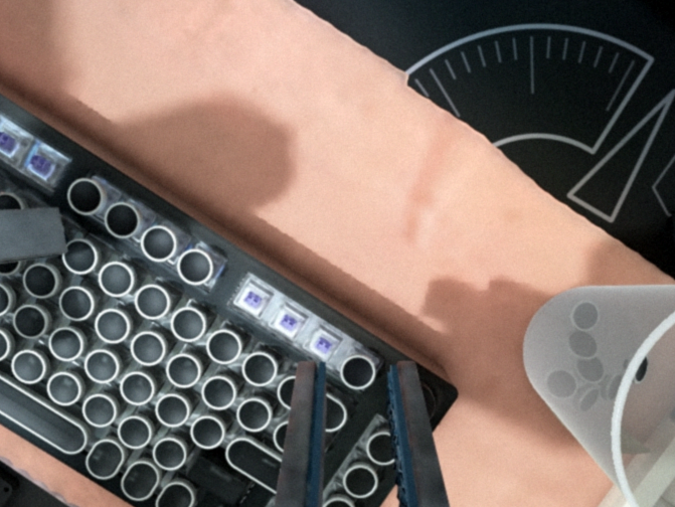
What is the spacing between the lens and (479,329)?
0.732 feet

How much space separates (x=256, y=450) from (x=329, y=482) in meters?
0.042

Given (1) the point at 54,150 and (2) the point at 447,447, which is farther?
(2) the point at 447,447

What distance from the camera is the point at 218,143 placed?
22.2 centimetres

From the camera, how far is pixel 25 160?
0.200 meters

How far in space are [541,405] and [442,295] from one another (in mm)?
82

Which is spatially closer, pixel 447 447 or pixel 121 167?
pixel 121 167

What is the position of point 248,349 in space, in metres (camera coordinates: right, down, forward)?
(-0.043, 0.047, 0.202)

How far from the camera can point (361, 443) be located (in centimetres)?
20.2

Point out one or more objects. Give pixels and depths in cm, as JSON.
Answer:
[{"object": "round black keycap", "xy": [196, 272], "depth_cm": 18.9}]

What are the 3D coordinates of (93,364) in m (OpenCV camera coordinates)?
(-0.113, 0.052, 0.195)

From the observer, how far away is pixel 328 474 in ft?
0.660

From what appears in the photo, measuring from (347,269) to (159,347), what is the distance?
0.099 metres

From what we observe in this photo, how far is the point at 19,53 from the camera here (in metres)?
0.222

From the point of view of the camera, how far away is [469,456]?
0.739 ft

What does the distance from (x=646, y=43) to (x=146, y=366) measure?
0.993 feet

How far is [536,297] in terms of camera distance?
0.222 m
